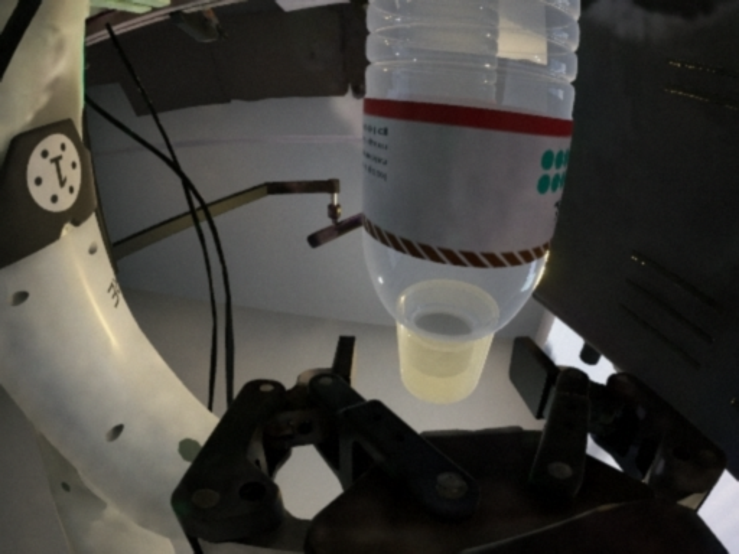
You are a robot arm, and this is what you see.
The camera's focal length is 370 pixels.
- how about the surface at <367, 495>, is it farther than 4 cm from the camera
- yep
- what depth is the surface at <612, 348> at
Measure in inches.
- It's 5.7 in away.
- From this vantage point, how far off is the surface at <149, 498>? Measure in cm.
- Approximately 17.0 cm.
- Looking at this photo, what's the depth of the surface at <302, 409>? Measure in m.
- 0.106 m from the camera.
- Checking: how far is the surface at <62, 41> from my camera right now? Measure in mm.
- It's about 106 mm away.
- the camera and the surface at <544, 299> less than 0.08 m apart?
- nope
